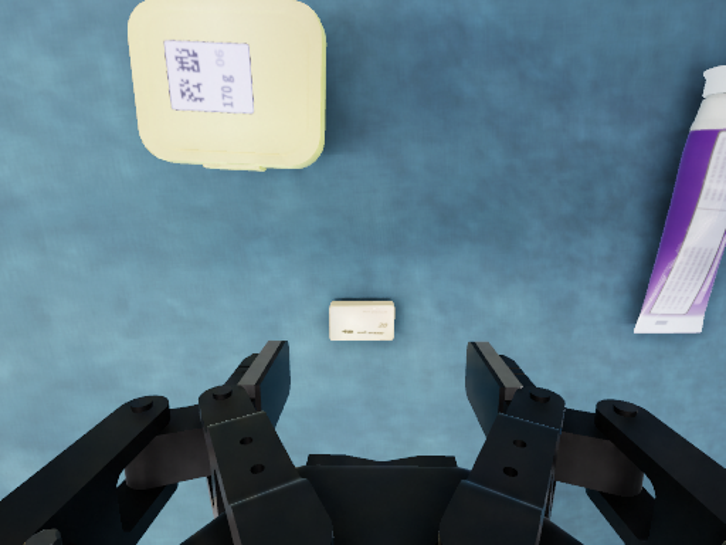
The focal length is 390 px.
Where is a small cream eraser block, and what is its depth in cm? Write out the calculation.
Location: (349, 324)
Endpoints: (328, 320), (393, 320)
Apparent span = 393 - 328 = 65 px
Physical span ≈ 4.3 cm
Distance = focal length × physical span / apparent span = 390 × 4.3 / 65 = 25.8 cm
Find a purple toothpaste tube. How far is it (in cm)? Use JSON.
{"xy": [679, 266], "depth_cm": 24.5}
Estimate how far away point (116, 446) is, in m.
0.084
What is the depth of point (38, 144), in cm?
25.5
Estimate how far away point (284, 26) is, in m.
0.178
